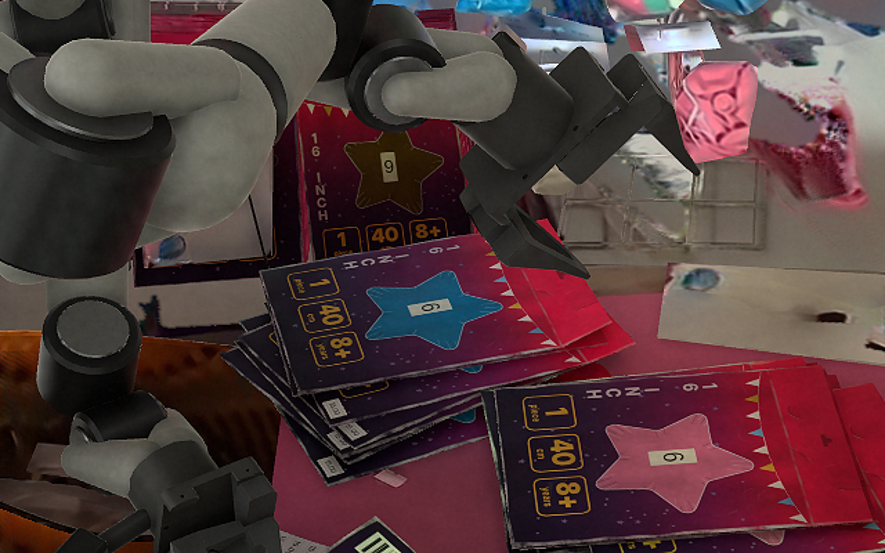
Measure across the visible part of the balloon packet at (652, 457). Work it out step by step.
Physical size ≈ 23.2 cm
Edge pixels: (503, 468), (847, 443)
Size in the image = √((847 − 503)² + (468 − 443)²) = 345 px
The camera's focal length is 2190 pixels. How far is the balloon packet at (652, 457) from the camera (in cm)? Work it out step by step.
Depth = focal length × physical size / size in the image = 2190 × 23.2 / 345 = 147.3 cm
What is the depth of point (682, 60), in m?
1.981
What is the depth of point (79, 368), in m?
1.392
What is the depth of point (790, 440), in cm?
148.5
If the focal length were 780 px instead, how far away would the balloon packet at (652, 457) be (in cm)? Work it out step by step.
Depth = focal length × physical size / size in the image = 780 × 23.2 / 345 = 52.5 cm
